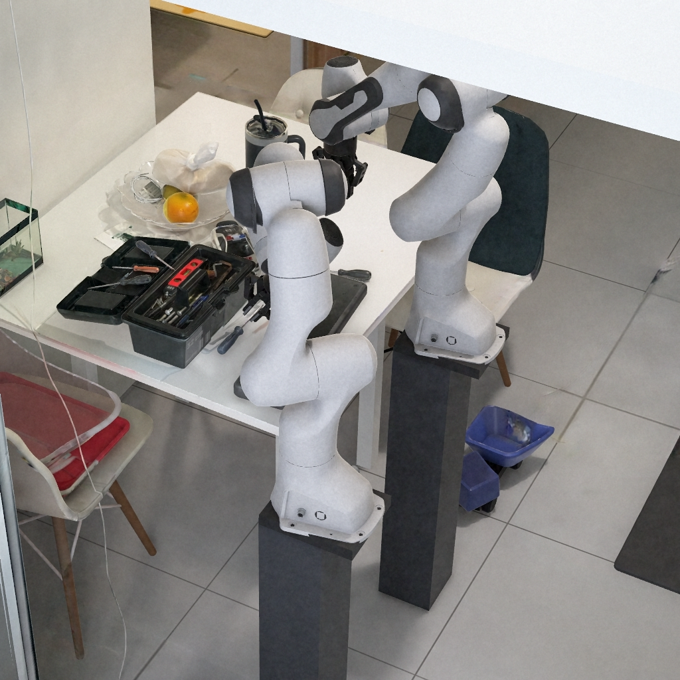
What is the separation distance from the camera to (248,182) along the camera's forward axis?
114.30 inches

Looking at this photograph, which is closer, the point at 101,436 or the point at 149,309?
the point at 149,309

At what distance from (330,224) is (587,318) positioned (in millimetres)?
1848

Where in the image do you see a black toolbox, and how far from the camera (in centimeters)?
(186, 299), 353.8 centimeters

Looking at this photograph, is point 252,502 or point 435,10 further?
point 252,502

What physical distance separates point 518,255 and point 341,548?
1.557 meters

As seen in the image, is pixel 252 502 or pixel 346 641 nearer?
pixel 346 641

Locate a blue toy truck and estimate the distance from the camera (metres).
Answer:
(482, 467), 4.288 metres

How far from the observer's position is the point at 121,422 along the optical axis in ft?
12.667

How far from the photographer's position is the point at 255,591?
4.101 m

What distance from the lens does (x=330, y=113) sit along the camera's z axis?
3411 mm

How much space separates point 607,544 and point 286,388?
161.7 cm

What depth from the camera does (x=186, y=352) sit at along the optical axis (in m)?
3.507

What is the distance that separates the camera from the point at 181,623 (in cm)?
401.1

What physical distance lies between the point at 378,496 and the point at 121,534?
1.243m

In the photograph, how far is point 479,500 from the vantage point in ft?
13.987

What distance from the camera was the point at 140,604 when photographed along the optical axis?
4.056 m

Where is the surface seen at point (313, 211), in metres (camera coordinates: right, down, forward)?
(-0.048, -0.231, 2.933)

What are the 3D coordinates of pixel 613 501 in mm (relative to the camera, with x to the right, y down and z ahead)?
(737, 435, 4387)
